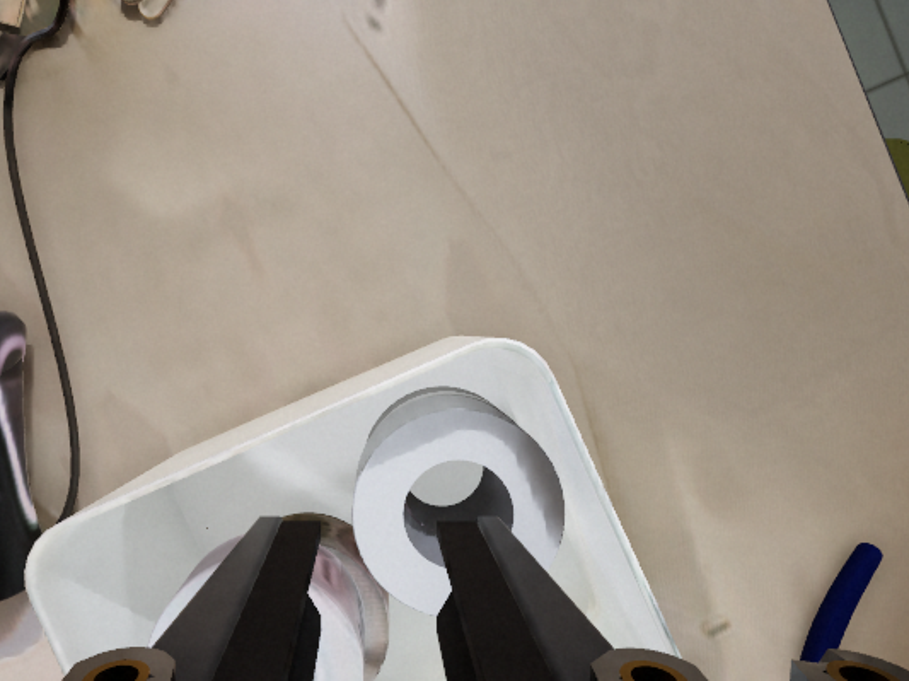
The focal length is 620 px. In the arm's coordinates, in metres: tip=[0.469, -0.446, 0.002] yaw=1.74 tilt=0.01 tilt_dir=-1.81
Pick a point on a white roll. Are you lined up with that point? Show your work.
White roll: at (503, 446)
Spot straight below the gripper: (378, 513)
Gap right in the picture ~ 0.031 m
Gap up in the picture ~ 0.017 m
Picture right, in the arm's axes = (cos(yaw), sin(yaw)) = (cos(1.74), sin(1.74)) = (-0.168, 0.986)
Picture up, in the arm's axes = (-sin(yaw), cos(yaw)) = (-0.986, -0.168)
Move = gap right * picture right + gap up * picture up = 0.031 * (-0.168, 0.986) + 0.017 * (-0.986, -0.168) = (-0.022, 0.028) m
Target = tip + move = (0.469, -0.446) + (-0.022, 0.028) = (0.447, -0.418) m
Distance to move = sqrt((-0.022)**2 + 0.028**2) = 0.036 m
Lined up (within 0.02 m)? 0.036 >= 0.02, so no
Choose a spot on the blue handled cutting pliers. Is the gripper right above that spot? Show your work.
Blue handled cutting pliers: at (855, 584)
Spot straight below the gripper: (378, 513)
Gap right in the picture ~ 0.159 m
Gap up in the picture ~ -0.040 m
Picture right, in the arm's axes = (cos(yaw), sin(yaw)) = (cos(1.74), sin(1.74)) = (-0.168, 0.986)
Picture up, in the arm's axes = (-sin(yaw), cos(yaw)) = (-0.986, -0.168)
Move = gap right * picture right + gap up * picture up = 0.159 * (-0.168, 0.986) + (-0.040) * (-0.986, -0.168) = (0.013, 0.163) m
Target = tip + move = (0.469, -0.446) + (0.013, 0.163) = (0.482, -0.283) m
Distance to move = sqrt(0.013**2 + 0.163**2) = 0.164 m
Lined up (within 0.02 m)? 0.164 >= 0.02, so no
